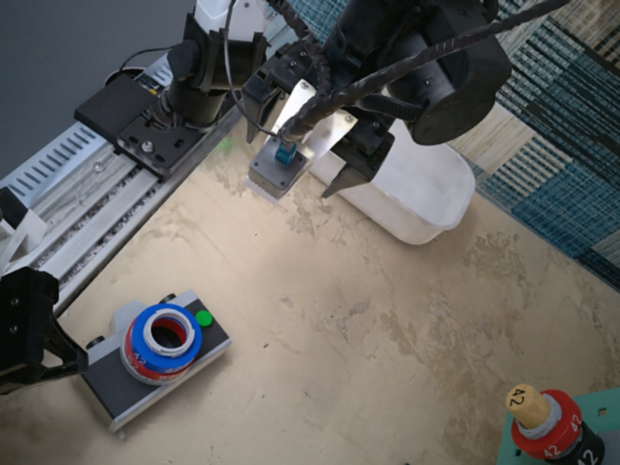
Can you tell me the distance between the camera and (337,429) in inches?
23.87

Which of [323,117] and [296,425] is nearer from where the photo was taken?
[323,117]

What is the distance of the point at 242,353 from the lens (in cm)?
60.7

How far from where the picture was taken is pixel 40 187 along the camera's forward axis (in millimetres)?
612

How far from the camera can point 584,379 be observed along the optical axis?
800 mm

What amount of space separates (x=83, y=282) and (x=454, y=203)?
19.53 inches

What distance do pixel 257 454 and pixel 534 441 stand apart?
249 mm

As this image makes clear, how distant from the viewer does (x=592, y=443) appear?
51.5 cm

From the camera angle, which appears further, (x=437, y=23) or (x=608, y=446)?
(x=608, y=446)

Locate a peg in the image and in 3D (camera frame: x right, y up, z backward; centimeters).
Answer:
(529, 405), at (18.7, -14.7, -50.5)

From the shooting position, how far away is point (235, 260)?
665 mm

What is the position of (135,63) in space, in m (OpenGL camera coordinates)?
(-0.225, 0.217, -0.762)

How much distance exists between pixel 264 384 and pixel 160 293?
14.1cm

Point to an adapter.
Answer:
(564, 425)

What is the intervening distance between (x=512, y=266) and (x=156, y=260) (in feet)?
1.693

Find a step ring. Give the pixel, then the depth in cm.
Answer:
(149,356), 49.5 cm

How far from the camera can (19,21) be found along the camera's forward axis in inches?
28.28

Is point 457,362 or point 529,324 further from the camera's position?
point 529,324

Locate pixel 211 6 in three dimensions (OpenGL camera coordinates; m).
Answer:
(-0.096, 0.221, -0.581)

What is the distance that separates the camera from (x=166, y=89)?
2.340 feet
